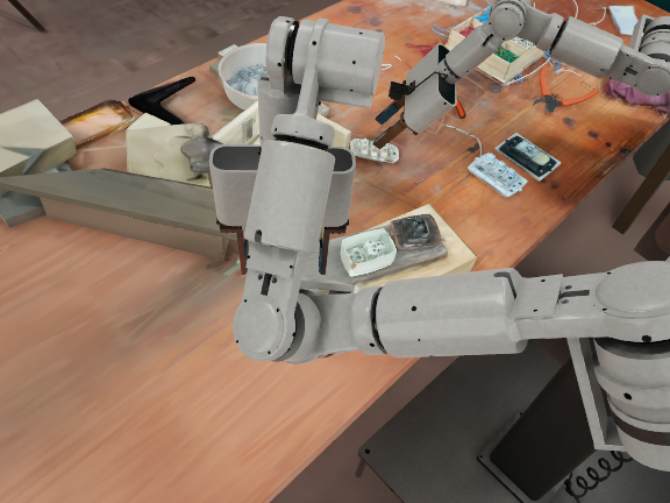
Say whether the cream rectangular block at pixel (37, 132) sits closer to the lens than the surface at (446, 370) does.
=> yep
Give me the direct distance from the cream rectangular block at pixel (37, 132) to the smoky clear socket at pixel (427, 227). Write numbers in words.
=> seven hundred twenty-five millimetres
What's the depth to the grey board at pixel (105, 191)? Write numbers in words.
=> one thousand seventy millimetres
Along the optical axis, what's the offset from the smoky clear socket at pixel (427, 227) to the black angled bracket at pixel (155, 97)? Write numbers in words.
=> two hundred forty-eight millimetres
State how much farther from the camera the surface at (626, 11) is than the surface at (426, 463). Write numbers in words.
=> three hundred forty-three millimetres
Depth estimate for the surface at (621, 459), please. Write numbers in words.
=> one thousand one hundred seventy-four millimetres
